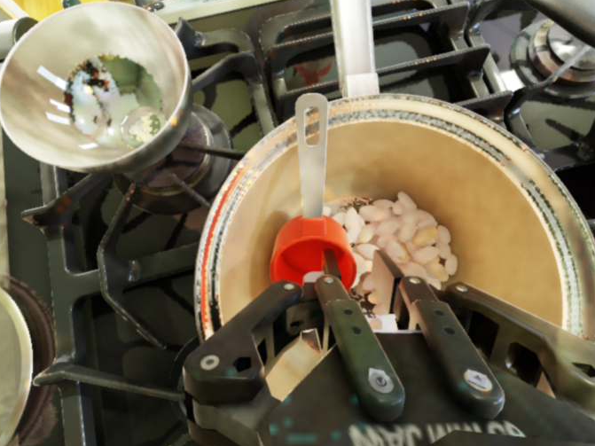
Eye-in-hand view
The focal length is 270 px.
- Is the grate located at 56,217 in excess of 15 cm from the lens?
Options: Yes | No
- Yes
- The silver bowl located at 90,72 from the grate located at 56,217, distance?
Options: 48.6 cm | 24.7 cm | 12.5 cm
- 12.5 cm
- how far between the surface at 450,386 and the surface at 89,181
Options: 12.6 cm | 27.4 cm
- 27.4 cm
